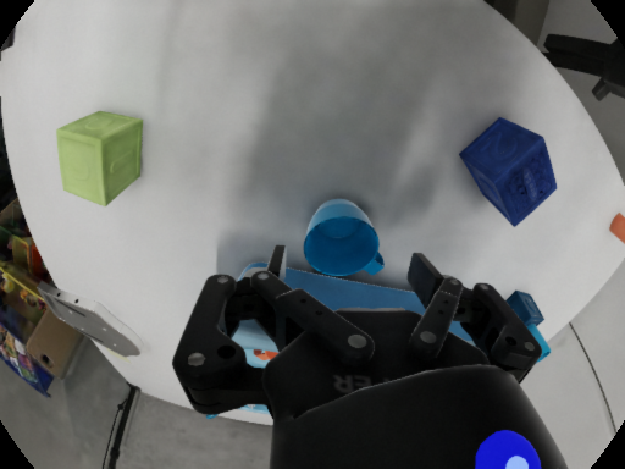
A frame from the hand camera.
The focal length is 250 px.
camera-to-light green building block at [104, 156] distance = 12.2 centimeters
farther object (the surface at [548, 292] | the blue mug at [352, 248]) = the surface at [548, 292]
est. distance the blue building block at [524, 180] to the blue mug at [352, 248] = 14.9 centimeters
